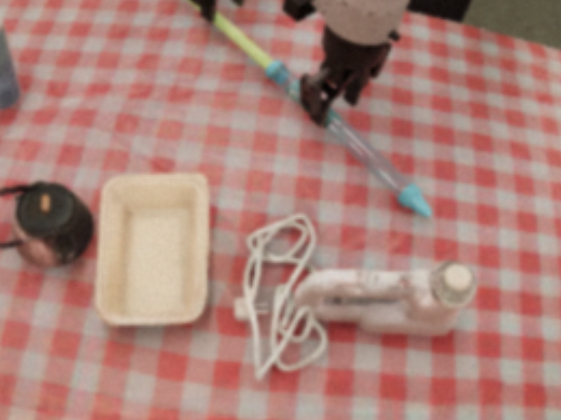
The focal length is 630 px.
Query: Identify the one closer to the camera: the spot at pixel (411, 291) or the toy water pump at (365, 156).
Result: The spot at pixel (411, 291)
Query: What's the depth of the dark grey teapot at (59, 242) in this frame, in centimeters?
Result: Approx. 67.1 centimeters
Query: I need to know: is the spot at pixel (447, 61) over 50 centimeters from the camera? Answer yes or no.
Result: Yes
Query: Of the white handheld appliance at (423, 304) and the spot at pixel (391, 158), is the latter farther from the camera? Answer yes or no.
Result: Yes
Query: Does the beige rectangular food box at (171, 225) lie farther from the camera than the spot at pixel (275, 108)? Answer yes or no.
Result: No
